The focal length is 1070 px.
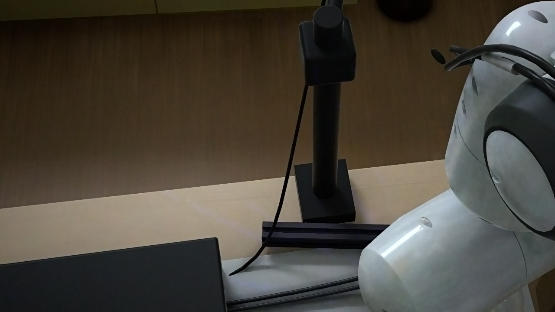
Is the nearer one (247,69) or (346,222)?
(346,222)

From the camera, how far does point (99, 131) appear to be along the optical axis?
2405mm

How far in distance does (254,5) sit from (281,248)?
1.138 metres

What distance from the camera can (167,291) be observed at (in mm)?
1277

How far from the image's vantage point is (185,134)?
2395 mm

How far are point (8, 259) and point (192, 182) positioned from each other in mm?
942

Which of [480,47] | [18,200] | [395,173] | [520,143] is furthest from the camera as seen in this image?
[18,200]

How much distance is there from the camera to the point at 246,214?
1435 millimetres

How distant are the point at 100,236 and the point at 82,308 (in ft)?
0.562

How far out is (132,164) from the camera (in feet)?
7.730

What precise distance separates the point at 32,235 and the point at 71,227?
2.05 inches

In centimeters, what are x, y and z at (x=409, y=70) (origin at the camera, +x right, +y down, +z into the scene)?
(30.6, -19.7, 247.6)

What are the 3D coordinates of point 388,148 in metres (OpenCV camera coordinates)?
(0.245, -0.017, 2.366)

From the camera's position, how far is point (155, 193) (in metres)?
1.456

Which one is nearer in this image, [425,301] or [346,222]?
[425,301]

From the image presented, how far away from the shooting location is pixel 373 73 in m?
2.475

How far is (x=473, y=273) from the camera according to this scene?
0.908 m

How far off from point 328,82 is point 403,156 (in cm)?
121.8

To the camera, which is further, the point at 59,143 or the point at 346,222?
the point at 59,143

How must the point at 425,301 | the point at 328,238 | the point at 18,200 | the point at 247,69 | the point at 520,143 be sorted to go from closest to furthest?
the point at 520,143 < the point at 425,301 < the point at 328,238 < the point at 18,200 < the point at 247,69

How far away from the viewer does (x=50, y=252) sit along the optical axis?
141.0cm

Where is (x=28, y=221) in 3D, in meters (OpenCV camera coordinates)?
(-0.334, 0.088, 1.436)

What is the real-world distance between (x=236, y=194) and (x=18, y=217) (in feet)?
0.967
